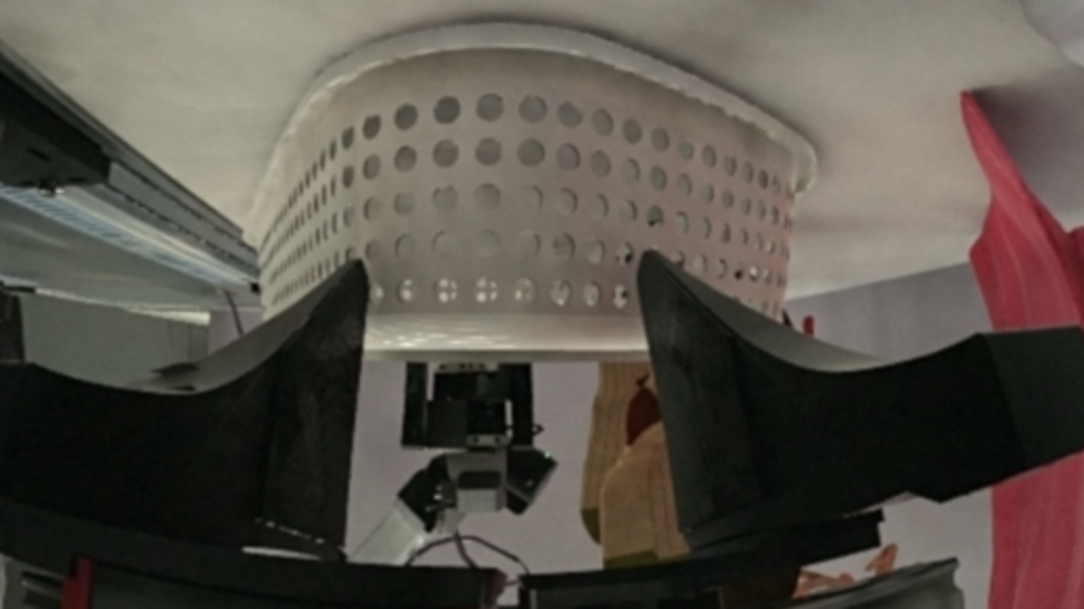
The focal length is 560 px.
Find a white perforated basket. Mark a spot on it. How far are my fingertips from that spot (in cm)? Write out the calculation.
Where the fingertips would meet: pixel (498, 248), depth ≈ 14.3 cm
White perforated basket: pixel (314, 124), depth ≈ 19.2 cm
Forward = object depth − fingertip depth = 19.2 − 14.3 = 4.9 cm
Right of the fingertips ≈ -6.9 cm
Down from the fingertips ≈ -5.0 cm
Distance = √(forward² + right² + down²) = √(4.9² + (-6.9)² + (-5.0)²) = 9.8 cm
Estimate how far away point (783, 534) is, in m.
0.073
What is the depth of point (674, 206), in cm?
17.1
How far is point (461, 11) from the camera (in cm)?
13.4
